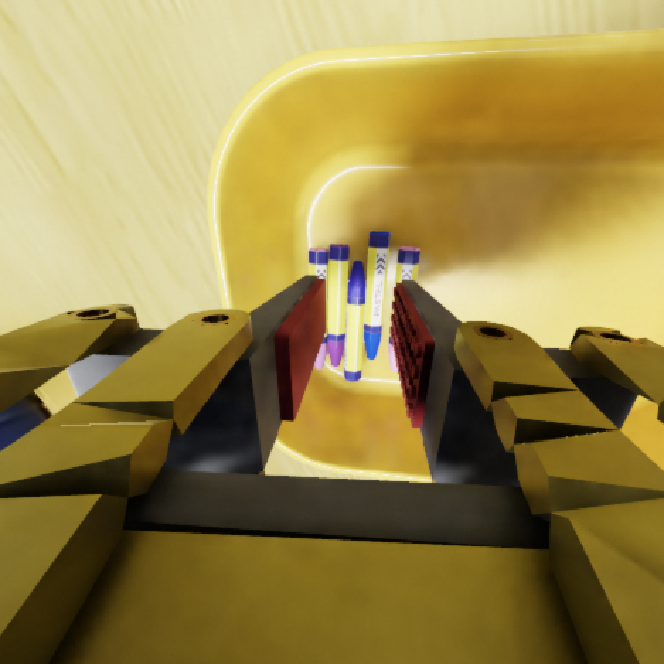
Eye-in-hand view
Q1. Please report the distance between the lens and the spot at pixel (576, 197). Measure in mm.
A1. 126 mm

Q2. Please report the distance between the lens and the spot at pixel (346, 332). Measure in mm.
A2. 172 mm

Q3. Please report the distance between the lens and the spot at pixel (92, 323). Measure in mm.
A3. 46 mm

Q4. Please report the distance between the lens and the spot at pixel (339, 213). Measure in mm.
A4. 156 mm

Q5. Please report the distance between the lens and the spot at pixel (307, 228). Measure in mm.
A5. 162 mm

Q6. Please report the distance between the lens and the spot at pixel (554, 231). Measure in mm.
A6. 133 mm

